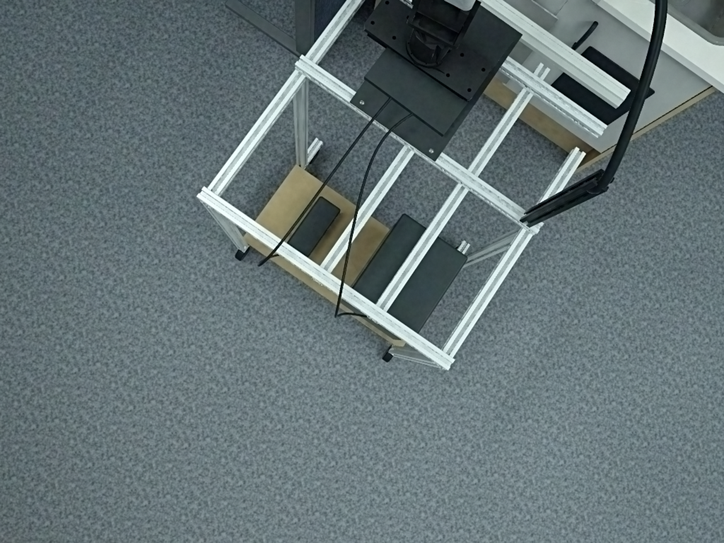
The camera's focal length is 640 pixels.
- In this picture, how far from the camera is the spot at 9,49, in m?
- 1.6 m
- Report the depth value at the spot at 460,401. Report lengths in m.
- 1.6 m
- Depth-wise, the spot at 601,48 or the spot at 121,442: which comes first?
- the spot at 601,48
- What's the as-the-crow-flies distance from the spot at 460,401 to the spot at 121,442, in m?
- 0.8 m
